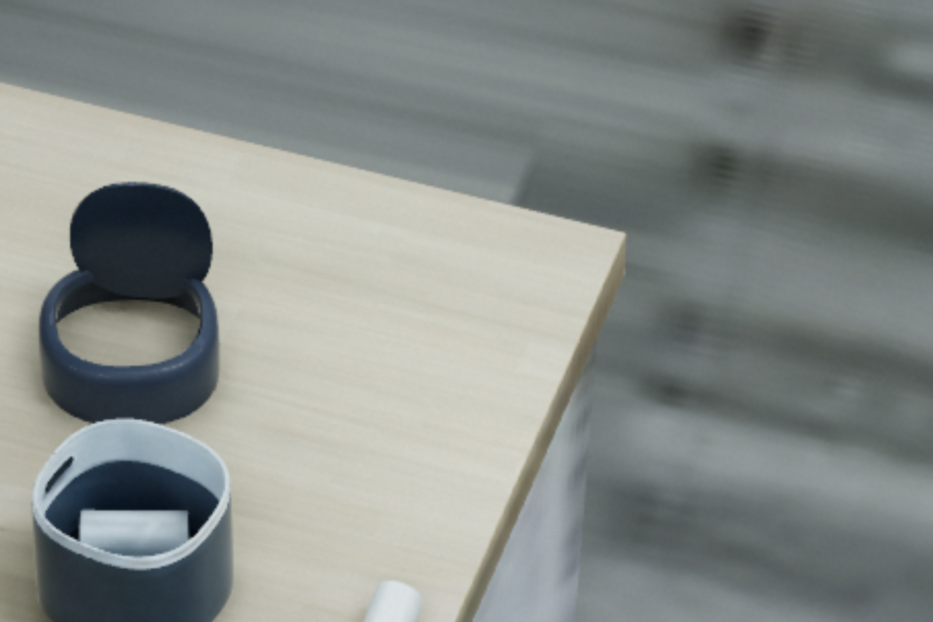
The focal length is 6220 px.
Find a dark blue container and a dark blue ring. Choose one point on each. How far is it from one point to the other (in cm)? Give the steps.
Dark blue container: at (116, 610), depth ≈ 442.4 cm
Dark blue ring: at (149, 232), depth ≈ 464.1 cm
Gap across the image ≈ 27.7 cm
Depth gap = 464.1 - 442.4 = 21.7 cm
Straight-line distance = √(gap across the image² + depth gap²) = √(27.7² + 21.7²) = 35.2 cm
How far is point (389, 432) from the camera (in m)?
4.616
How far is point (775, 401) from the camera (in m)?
5.847
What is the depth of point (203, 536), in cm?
440.4
